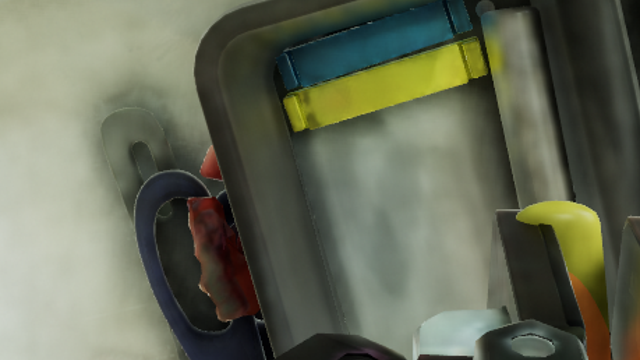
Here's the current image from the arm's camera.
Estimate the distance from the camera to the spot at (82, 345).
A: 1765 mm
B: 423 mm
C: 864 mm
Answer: B
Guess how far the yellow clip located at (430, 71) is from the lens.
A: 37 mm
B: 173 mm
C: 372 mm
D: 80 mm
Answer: C
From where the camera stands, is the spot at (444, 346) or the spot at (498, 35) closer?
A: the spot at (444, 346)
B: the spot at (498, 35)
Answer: A
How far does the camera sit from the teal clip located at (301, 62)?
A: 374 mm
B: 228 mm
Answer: A
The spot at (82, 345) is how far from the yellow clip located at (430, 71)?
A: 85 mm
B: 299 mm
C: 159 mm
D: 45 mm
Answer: C
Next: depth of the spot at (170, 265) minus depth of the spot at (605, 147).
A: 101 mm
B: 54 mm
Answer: B
